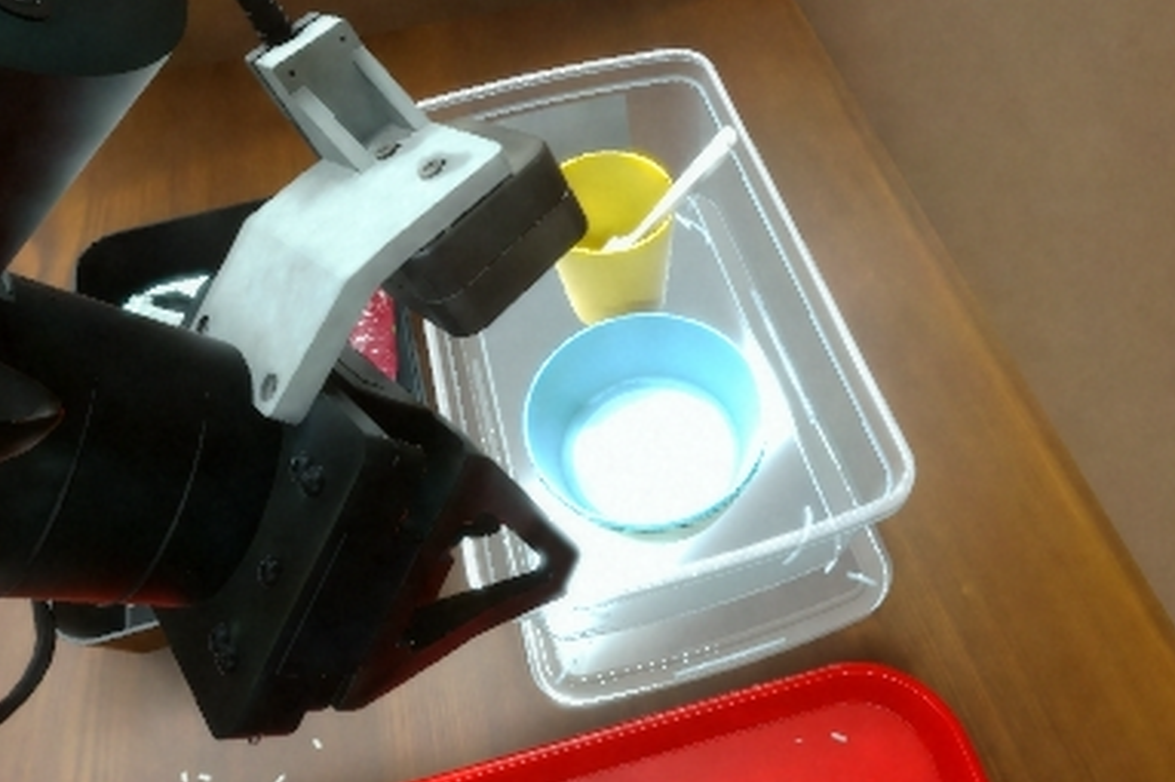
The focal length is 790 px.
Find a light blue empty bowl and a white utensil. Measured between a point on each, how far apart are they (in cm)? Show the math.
Light blue empty bowl: at (624, 421), depth ~ 43.6 cm
White utensil: at (707, 167), depth ~ 38.1 cm
Offset in the image plane ~ 12.9 cm
Depth offset = 43.6 - 38.1 = 5.5 cm
Straight-line distance = sqrt(offset in the image plane**2 + depth offset**2) = sqrt(12.9**2 + 5.5**2) = 14.0 cm
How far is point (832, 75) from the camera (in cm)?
62.2
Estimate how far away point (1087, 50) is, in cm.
36.8
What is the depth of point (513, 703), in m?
0.385
